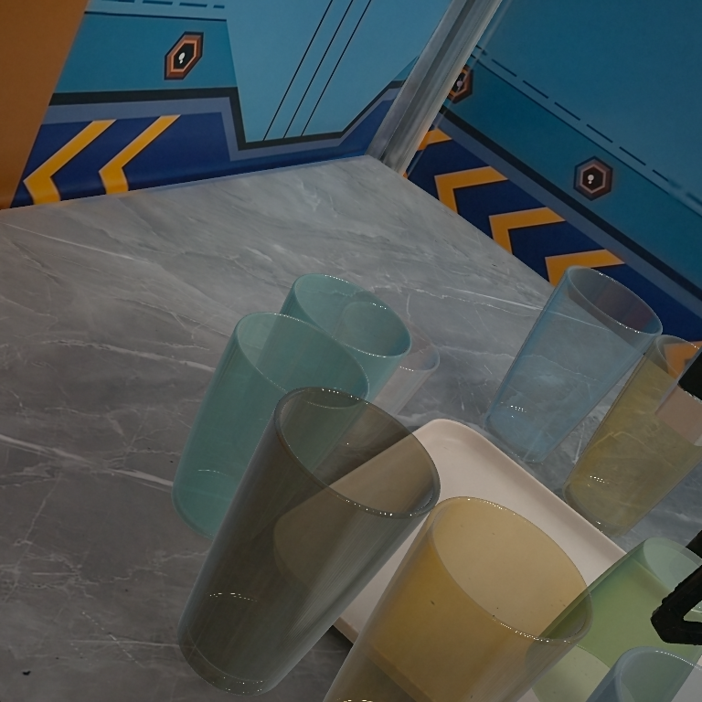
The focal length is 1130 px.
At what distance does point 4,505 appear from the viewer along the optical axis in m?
0.570

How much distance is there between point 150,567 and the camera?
0.587 metres

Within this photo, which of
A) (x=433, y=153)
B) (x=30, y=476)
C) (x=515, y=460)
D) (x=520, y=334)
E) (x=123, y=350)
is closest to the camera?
(x=30, y=476)

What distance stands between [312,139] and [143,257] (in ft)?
1.305

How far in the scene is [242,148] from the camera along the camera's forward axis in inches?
42.52

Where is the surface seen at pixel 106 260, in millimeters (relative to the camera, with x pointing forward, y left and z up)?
(816, 177, 66)

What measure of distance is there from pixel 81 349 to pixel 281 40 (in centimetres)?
42.2

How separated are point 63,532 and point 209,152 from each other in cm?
53.5

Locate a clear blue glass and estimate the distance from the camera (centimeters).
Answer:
(524, 412), 85.2 centimeters

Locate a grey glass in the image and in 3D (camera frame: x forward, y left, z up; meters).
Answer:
(356, 467), at (0.553, -0.003, -0.057)

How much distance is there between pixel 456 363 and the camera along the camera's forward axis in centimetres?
95.3

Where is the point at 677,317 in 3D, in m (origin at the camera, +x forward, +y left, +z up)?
(1.234, -0.358, 0.037)

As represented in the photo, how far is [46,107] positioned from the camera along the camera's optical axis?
80.7 centimetres

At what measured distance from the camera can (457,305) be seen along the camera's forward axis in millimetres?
1050

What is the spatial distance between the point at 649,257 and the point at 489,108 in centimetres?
24.9

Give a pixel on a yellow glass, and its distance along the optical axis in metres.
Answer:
[430, 643], 0.471 metres

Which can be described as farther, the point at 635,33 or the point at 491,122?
the point at 491,122

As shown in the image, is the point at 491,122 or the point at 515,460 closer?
the point at 515,460

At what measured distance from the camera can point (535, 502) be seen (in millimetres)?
820

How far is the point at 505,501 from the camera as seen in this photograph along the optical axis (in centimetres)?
80.5
